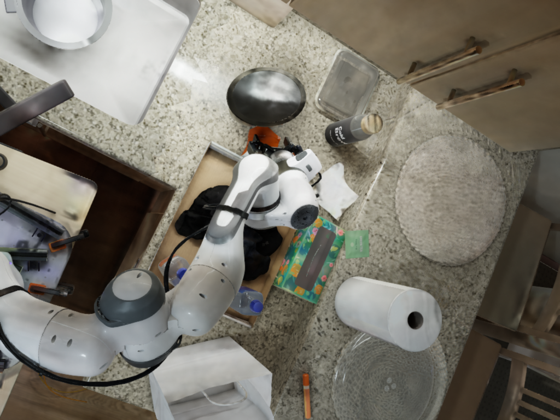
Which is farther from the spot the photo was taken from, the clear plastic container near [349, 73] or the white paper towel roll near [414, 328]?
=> The clear plastic container is more distant.
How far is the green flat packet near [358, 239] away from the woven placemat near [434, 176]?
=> 0.31 m or so.
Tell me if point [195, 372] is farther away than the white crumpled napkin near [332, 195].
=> No.
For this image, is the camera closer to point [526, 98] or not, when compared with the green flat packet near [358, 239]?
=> Yes.
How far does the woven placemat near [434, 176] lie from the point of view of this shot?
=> Approximately 1.58 m.
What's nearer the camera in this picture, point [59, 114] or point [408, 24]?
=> That would be point [408, 24].
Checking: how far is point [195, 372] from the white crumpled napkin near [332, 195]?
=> About 0.65 m, straight-line.
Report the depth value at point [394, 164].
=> The depth is 1.54 m.
